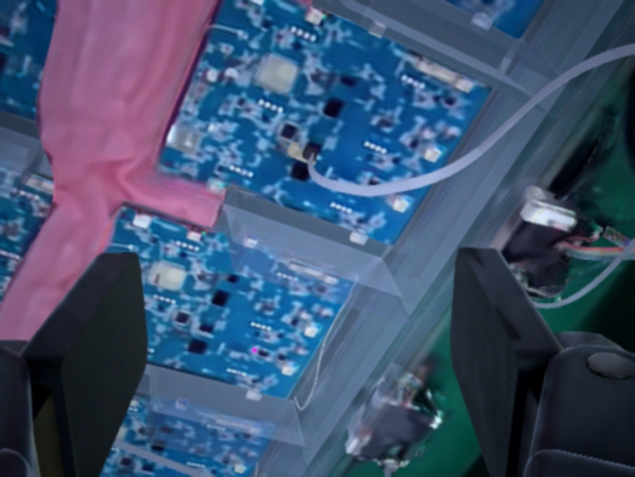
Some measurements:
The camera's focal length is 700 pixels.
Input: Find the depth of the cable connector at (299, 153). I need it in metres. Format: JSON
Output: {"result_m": 0.363}
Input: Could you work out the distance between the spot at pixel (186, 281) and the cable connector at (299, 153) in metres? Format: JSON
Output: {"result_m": 0.106}
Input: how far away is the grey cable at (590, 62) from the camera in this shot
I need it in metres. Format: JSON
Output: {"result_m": 0.311}
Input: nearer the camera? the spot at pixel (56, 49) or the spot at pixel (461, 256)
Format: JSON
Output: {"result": "spot at pixel (461, 256)"}
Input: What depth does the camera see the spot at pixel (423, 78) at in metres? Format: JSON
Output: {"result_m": 0.355}
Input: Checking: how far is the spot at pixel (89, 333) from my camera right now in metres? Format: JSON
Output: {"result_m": 0.092}
